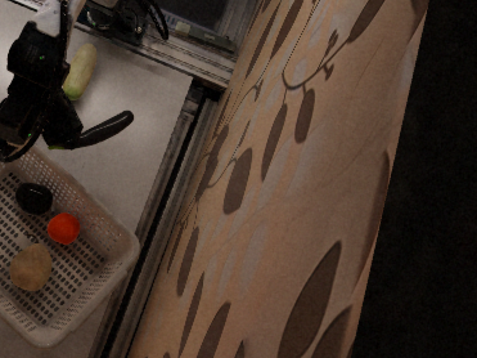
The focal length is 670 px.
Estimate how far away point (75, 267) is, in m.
1.287
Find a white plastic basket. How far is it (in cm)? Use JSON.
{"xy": [125, 247], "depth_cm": 123.8}
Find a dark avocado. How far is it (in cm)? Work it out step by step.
Position in the image: (32, 200)
Edge pixels: (14, 194), (52, 204)
Apparent size = √((52 - 14)² + (204 - 194)²) = 39 px
Actual size ≈ 7.5 cm
Depth = focal length × actual size / apparent size = 670 × 7.5 / 39 = 128.8 cm
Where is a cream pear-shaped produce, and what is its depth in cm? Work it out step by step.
Position in the image: (25, 263)
Edge pixels: (20, 288), (43, 244)
Apparent size = √((43 - 20)² + (288 - 244)²) = 50 px
Actual size ≈ 8.8 cm
Depth = focal length × actual size / apparent size = 670 × 8.8 / 50 = 117.9 cm
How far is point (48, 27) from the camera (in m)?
0.971
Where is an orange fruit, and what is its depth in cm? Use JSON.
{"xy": [57, 229], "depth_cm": 125.3}
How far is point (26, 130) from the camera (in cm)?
101.0
